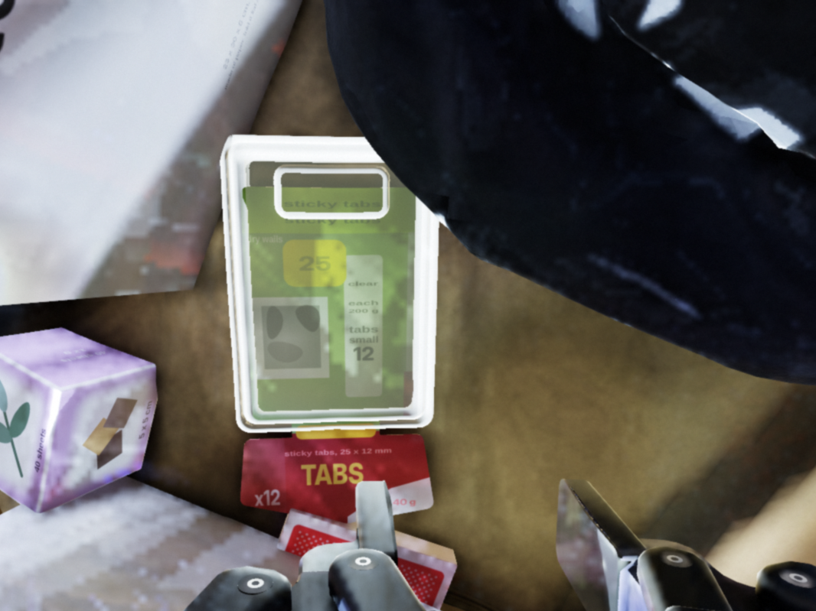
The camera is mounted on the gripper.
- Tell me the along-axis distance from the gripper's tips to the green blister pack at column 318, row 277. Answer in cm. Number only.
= 14.6
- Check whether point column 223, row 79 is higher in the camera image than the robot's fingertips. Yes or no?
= Yes
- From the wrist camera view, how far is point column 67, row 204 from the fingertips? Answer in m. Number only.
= 0.162
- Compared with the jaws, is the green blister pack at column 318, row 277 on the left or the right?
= left
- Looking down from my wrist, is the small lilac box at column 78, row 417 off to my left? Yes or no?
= Yes
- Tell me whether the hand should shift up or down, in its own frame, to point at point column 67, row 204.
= up
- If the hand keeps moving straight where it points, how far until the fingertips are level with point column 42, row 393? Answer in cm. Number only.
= 12.0
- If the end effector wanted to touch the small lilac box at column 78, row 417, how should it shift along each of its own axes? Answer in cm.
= left by 15.0, down by 1.3 and forward by 12.8
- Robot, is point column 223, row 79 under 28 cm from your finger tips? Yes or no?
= Yes
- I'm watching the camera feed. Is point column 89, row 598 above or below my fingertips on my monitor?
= Below
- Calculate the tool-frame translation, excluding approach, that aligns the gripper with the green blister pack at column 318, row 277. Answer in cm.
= left by 4.5 and up by 4.7
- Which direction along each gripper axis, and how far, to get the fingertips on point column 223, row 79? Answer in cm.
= left by 8.0, up by 12.9 and forward by 11.7
